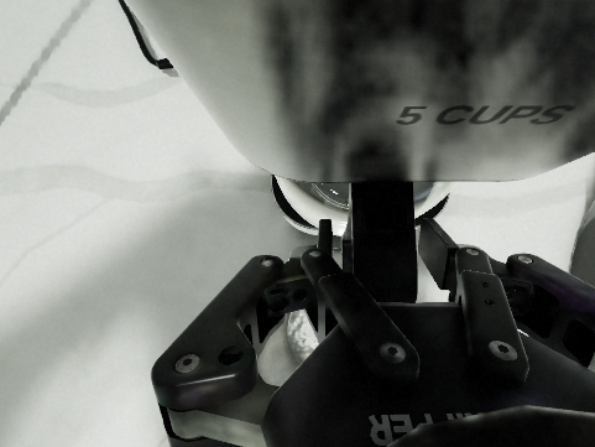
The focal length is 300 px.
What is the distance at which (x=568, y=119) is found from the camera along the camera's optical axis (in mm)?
53

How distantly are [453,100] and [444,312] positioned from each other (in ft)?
0.214

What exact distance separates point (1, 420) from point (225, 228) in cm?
22.4

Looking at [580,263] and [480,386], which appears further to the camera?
[580,263]

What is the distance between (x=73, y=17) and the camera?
335 millimetres

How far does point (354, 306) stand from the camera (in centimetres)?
8.4

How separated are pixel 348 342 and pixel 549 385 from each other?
0.047m

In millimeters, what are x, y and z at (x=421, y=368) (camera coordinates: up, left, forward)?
(-35, -31, 71)

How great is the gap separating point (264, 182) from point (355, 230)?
0.177 meters

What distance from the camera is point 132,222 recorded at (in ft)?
0.958

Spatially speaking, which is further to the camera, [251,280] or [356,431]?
[251,280]

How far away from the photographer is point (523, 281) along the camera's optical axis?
0.105m

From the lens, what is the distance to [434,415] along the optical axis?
0.061 m

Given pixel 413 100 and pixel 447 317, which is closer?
pixel 413 100

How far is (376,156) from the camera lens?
77 mm

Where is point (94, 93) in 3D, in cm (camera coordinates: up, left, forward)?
(12.8, 19.3, 31.8)

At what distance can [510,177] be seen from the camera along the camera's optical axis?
92 millimetres

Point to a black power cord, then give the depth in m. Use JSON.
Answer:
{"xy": [162, 65], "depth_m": 0.284}
